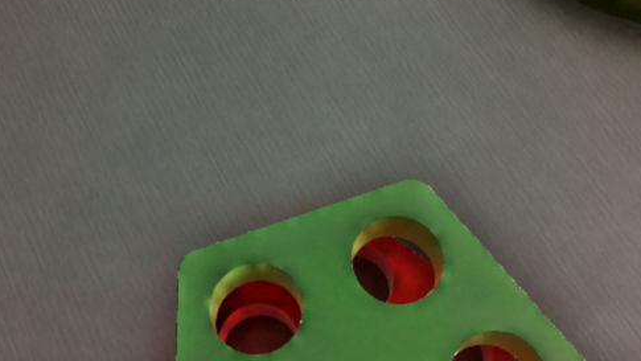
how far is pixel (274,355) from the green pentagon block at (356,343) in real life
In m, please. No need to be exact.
0.01 meters
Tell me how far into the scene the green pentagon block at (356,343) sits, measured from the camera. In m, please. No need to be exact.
0.11 meters
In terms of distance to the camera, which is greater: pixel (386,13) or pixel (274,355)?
pixel (386,13)
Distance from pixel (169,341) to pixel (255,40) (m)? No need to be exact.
0.06 meters
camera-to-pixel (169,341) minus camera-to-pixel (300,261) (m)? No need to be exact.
0.03 meters
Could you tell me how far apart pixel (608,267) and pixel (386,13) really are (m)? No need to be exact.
0.06 meters
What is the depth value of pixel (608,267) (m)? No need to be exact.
0.15 meters
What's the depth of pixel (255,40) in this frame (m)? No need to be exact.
0.17 meters
